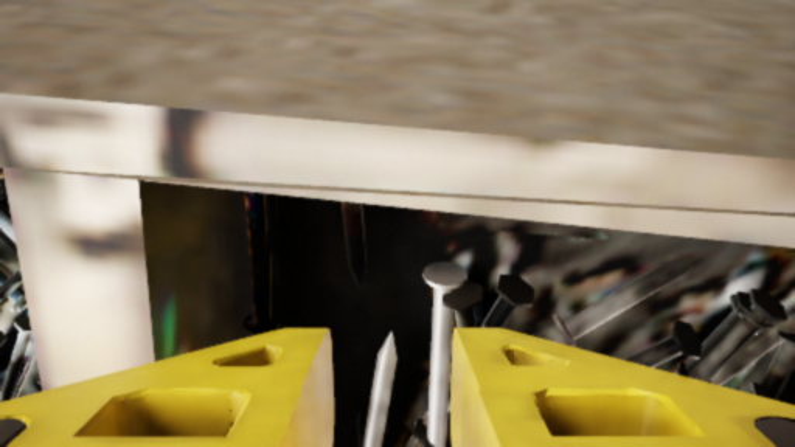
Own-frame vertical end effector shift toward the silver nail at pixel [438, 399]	down
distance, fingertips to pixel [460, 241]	1.9 cm
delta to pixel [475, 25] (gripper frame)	right 0.9 cm / up 3.1 cm / forward 2.2 cm
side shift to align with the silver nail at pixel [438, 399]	right 0.6 cm
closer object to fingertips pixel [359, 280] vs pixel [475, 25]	pixel [359, 280]
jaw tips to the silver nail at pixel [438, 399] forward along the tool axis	1.2 cm
